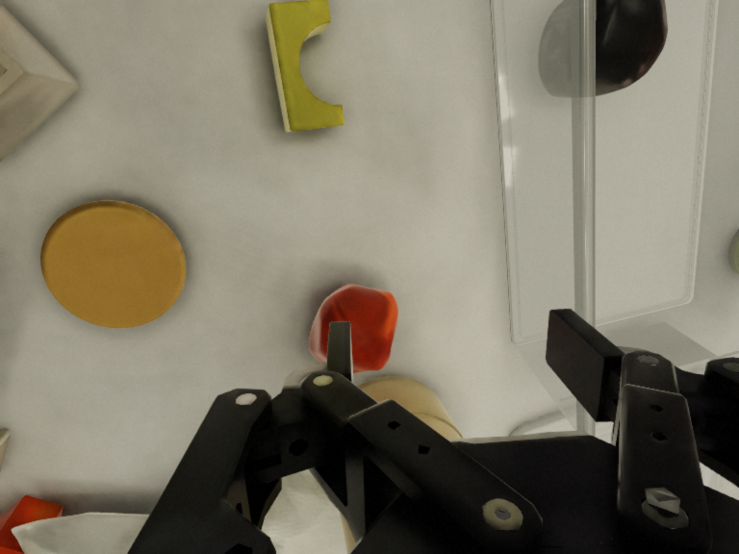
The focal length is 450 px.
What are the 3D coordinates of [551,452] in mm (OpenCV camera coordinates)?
(37, 36, 92)

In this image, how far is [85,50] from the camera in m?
0.237

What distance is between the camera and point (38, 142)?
9.64 inches

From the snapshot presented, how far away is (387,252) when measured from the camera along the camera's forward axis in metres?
0.305

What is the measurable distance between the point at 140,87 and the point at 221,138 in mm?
48

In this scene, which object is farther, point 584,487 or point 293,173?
point 293,173

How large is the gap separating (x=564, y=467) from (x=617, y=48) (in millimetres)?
234

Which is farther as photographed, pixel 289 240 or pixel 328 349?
pixel 289 240

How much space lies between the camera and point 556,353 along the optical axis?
15.7 centimetres

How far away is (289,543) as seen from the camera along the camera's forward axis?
1.020 ft

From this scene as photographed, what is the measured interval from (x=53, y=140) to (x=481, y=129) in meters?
0.250

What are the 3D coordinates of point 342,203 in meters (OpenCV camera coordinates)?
(-0.017, -0.047, 0.289)

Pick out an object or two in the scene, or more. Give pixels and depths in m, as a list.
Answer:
- yellow arch block [294,28]: 0.226 m
- round disc [140,273]: 0.258 m

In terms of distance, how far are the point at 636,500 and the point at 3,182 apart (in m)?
0.311

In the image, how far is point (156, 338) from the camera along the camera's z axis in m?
0.289

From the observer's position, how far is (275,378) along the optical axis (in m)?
0.315

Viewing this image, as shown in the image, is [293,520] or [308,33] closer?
[308,33]

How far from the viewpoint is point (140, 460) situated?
312 mm
